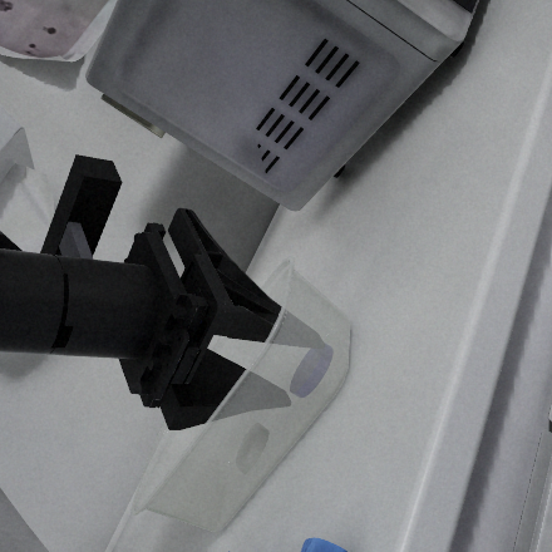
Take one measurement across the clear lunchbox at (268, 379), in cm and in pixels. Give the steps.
Physical size ≈ 16.7 cm
Edges: (165, 516), (329, 300)
Apparent size = √((329 - 165)² + (516 - 300)²) = 271 px
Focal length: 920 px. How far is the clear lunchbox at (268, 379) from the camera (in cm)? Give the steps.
Depth = focal length · physical size / apparent size = 920 · 16.7 / 271 = 56.7 cm
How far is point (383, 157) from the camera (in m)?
0.778
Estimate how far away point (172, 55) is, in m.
0.790
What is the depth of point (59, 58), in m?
1.018
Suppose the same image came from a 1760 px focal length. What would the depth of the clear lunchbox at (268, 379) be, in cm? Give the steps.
Depth = focal length · physical size / apparent size = 1760 · 16.7 / 271 = 108.5 cm
